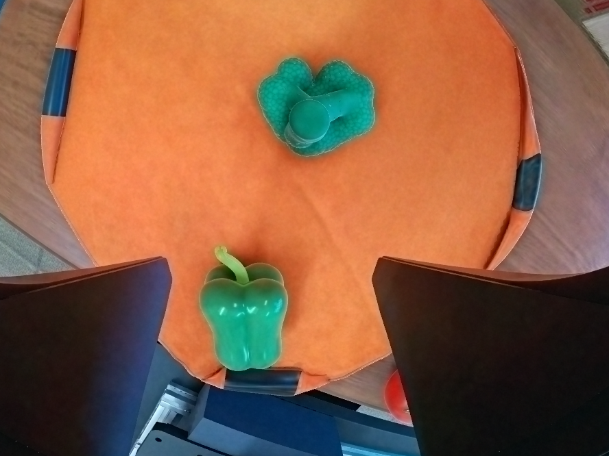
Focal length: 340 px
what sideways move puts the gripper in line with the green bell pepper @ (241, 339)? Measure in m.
left: 0.014m
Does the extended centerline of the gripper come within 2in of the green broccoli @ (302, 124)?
yes
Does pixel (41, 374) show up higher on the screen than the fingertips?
no
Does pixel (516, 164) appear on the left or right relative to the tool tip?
right
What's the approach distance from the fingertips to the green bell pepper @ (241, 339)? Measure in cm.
around 1.3cm
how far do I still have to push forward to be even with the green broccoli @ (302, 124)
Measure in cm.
around 4.8cm
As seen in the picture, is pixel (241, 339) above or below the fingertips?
below
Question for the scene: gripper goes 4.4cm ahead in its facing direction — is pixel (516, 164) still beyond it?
yes
